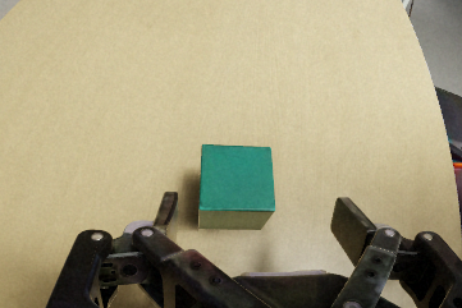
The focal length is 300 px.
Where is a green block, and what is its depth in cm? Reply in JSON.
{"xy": [247, 169], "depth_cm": 20.6}
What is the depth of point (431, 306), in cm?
8.6
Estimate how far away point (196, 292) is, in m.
0.077
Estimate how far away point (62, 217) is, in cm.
22.8
